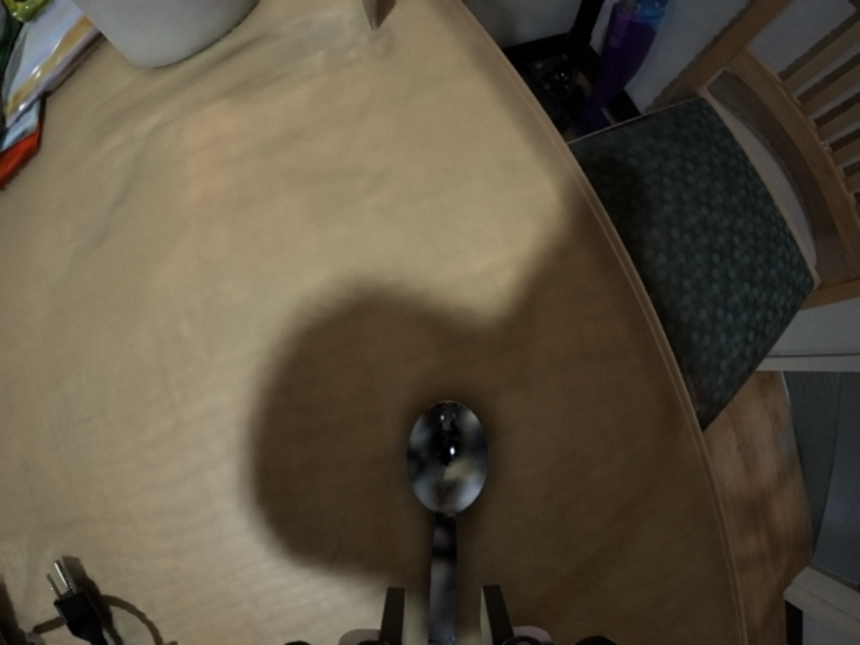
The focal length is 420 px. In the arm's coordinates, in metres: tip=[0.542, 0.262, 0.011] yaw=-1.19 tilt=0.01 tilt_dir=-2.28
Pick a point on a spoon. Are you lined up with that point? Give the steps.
Spoon: pixel (440, 436)
Spot straight below the gripper: (442, 589)
Offset right in the picture ≈ -0.001 m
Offset up in the picture ≈ 0.066 m
Picture right, in the arm's axes = (cos(yaw), sin(yaw)) = (cos(-1.19), sin(-1.19)) = (0.372, -0.928)
Picture up, in the arm's axes = (-sin(yaw), cos(yaw)) = (0.928, 0.372)
Move = offset right × picture right + offset up × picture up = -0.001 × (0.372, -0.928) + 0.066 × (0.928, 0.372) = (0.061, 0.025) m
Goal = tip + move = (0.542, 0.262) + (0.061, 0.025) = (0.603, 0.287) m
Length of the move = √(0.061² + 0.025²) = 0.066 m
Lined up (within 0.02 m)? 0.066 ≥ 0.02, so no
